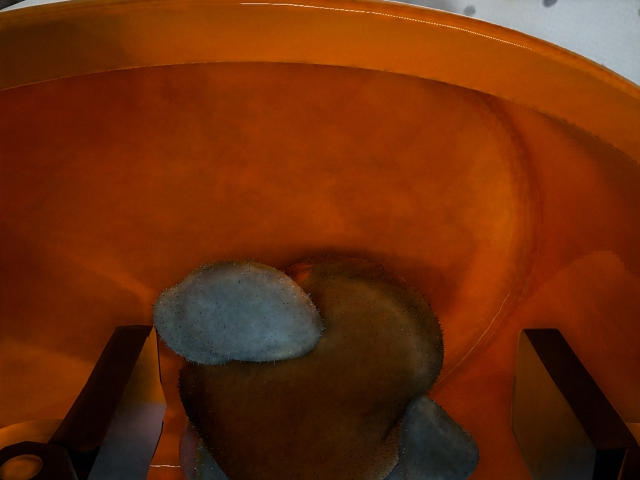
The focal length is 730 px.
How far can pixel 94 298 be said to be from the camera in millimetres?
130

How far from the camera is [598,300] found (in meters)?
0.13

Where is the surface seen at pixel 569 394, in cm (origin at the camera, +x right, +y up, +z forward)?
(3.7, -2.3, 10.7)

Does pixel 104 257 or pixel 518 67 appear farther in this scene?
pixel 104 257

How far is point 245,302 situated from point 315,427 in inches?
0.96

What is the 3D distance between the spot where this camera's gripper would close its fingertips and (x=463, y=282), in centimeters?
3.0

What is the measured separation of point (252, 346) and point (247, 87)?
3.8cm

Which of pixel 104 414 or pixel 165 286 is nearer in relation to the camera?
pixel 104 414

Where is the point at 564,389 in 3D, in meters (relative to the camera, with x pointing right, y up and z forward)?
(0.036, -0.022, 0.108)

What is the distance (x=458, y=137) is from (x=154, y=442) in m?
0.07

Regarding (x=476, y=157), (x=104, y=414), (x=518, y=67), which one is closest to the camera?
(x=518, y=67)

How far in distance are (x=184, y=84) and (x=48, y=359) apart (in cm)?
6.7

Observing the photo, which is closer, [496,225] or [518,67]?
[518,67]

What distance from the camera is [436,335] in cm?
12.1

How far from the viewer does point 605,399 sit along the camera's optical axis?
10.6 cm

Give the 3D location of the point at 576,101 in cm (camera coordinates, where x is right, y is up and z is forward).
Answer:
(2.3, 1.3, 6.6)

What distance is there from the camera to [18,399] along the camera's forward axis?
0.15 meters

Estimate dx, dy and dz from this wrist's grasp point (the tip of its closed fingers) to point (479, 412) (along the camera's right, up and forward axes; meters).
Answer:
(0.032, -0.017, 0.022)

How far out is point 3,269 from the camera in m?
0.12

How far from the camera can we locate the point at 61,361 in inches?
5.58

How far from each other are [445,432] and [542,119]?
5.1 cm

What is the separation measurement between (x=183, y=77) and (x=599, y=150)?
5.7cm

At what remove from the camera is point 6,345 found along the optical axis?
13.6 centimetres

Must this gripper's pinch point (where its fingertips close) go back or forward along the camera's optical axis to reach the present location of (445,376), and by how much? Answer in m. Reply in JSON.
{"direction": "forward", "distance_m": 0.029}

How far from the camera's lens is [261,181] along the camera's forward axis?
0.387 ft

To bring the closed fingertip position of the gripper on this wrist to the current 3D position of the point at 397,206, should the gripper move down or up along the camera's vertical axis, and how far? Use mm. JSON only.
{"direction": "up", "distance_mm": 27}

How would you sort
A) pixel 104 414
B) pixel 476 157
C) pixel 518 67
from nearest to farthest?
pixel 518 67 < pixel 104 414 < pixel 476 157
